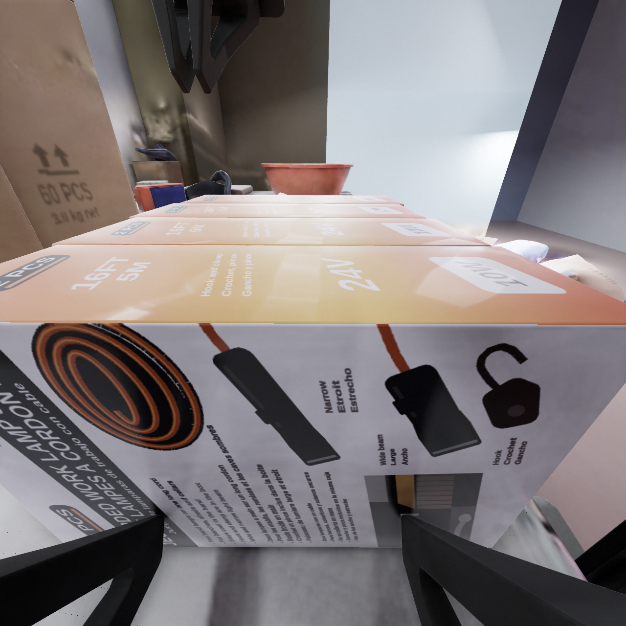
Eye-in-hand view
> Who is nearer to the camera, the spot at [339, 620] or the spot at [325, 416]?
Going with the spot at [325, 416].
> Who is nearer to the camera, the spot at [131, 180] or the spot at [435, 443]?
Going with the spot at [435, 443].
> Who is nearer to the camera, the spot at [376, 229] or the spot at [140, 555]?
Going with the spot at [140, 555].
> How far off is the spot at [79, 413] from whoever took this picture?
It's 6.3 centimetres away.
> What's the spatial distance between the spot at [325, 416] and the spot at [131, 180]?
Estimated: 144.9 centimetres.
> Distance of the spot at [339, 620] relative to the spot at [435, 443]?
It's about 7.3 centimetres.
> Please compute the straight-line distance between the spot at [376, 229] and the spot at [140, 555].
My estimate is 14.2 centimetres.
